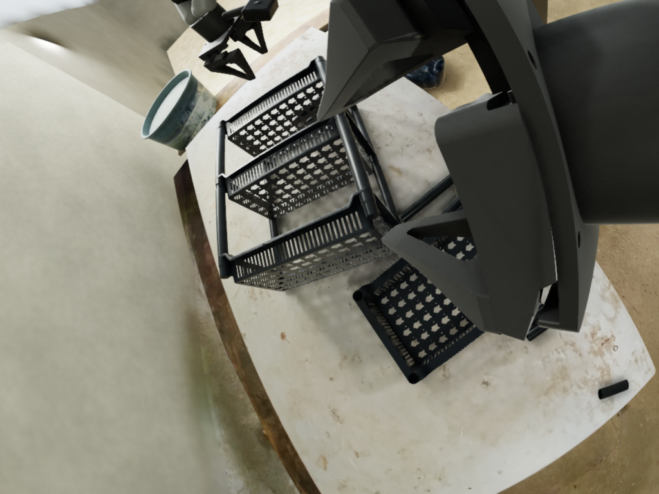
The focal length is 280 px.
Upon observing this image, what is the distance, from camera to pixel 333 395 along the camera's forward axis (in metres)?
0.45

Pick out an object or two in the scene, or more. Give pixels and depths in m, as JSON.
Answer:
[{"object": "black loose tray", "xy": [423, 370], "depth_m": 0.357}, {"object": "blue-grey round container", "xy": [177, 111], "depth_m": 0.977}, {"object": "black shelf rack", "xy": [282, 111], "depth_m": 0.487}, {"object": "long black rod", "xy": [419, 204], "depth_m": 0.439}]

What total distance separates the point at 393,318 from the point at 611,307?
1.189 feet

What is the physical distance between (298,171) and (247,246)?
202mm

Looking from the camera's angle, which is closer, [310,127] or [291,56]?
[310,127]

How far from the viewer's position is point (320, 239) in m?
0.35

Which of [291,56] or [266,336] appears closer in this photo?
[266,336]

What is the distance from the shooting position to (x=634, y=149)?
28 mm

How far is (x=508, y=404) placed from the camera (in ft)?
1.04

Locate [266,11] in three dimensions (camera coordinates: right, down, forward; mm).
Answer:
(-85, -317, 283)

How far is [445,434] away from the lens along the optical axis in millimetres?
346

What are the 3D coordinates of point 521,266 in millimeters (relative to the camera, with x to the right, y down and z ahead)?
(50, 5, 63)

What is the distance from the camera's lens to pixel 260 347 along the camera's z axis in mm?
541

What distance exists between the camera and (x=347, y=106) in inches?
4.73

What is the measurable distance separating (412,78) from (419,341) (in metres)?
1.26

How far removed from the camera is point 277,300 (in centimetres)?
54.8

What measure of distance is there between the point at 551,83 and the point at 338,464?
0.56m

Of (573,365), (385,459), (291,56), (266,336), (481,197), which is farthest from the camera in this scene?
(291,56)
